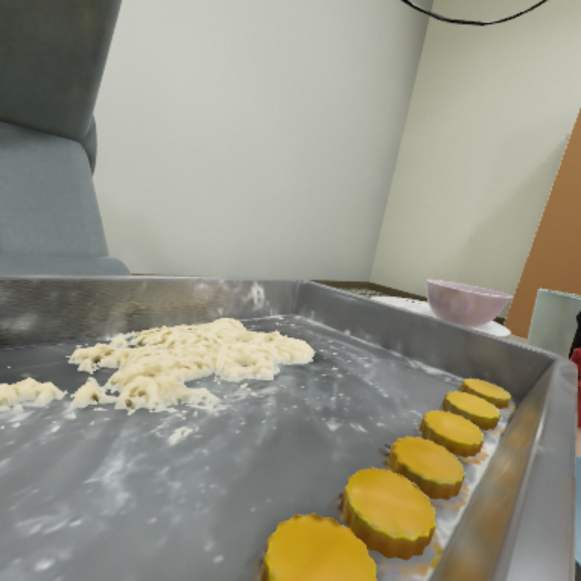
Measured from the camera, the pink small bowl @ x=475, y=298 is 32.1 centimetres away.
Measured from the camera, the spot at pixel x=289, y=335 is 34.6 centimetres away.
In terms of distance to the camera, between the spot at pixel x=49, y=543 and the spot at pixel x=336, y=370 the larger belongs to the spot at pixel x=336, y=370.
